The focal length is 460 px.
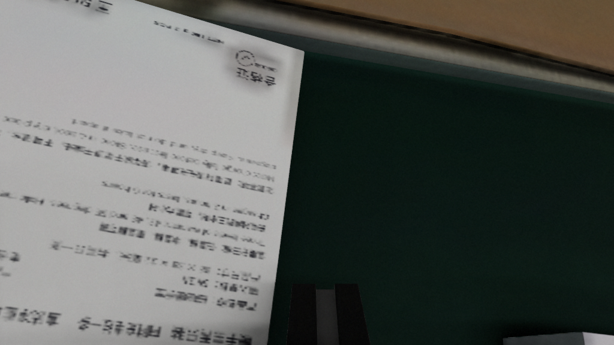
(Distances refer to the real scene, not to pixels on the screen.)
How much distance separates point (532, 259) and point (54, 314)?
20.7cm

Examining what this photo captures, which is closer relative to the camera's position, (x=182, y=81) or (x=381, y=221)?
(x=182, y=81)

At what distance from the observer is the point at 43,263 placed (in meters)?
0.120

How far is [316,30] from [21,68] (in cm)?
12.9

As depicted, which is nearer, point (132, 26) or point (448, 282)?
point (132, 26)

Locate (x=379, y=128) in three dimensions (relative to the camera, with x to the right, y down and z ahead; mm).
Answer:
(35, -22, 227)

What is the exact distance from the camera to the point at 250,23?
212 millimetres

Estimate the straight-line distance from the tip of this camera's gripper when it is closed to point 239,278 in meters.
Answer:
0.028

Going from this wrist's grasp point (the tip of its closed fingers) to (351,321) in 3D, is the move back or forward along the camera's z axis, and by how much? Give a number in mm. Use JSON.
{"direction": "back", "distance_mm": 18}

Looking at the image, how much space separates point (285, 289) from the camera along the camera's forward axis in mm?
182

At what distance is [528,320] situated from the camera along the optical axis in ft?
0.699

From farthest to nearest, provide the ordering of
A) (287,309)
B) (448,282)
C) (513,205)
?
(513,205), (448,282), (287,309)

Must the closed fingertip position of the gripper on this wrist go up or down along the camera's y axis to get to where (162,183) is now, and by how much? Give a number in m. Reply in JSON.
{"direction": "up", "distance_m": 0.041}

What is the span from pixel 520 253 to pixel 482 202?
3.0 cm

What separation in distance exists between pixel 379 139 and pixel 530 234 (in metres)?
0.091

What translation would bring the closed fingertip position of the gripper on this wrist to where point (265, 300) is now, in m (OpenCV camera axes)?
(-0.017, -0.007, 0.001)

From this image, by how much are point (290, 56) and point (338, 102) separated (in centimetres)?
5.8

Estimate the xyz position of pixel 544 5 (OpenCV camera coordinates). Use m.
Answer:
(0.146, -0.103, 0.284)

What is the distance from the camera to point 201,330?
0.415 feet

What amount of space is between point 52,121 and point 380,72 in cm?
15.9

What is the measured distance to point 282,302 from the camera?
18.0 centimetres

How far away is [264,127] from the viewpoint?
0.513ft

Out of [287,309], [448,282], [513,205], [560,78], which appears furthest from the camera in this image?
[560,78]

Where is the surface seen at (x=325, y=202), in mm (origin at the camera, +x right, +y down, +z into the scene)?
(8, 13, 202)

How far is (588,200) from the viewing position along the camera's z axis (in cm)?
25.5

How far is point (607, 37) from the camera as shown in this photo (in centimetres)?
29.2

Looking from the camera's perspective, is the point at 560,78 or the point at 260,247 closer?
the point at 260,247
